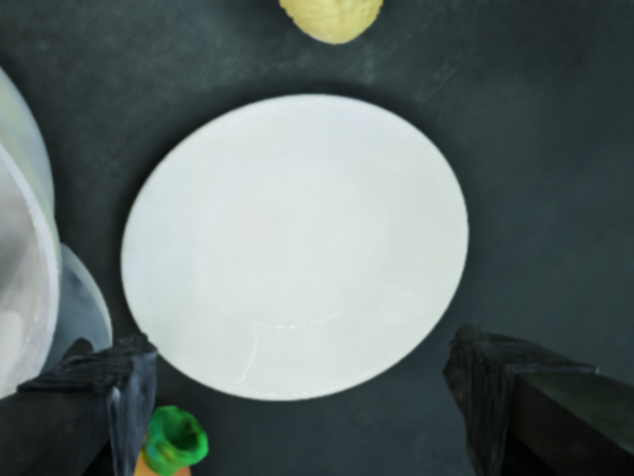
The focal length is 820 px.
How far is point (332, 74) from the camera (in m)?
0.22
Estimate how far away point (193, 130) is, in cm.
22.6
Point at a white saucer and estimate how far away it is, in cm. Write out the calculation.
Position in the image: (309, 247)
Edges: (125, 295), (463, 199)
Span in pixels = sqrt((463 - 125)^2 + (295 - 199)^2) = 351 px
True span: about 10.0 cm
Distance from the camera = focal length * true span / span in pixels = 820 * 10.0 / 351 = 23.4 cm
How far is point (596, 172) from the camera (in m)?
0.25
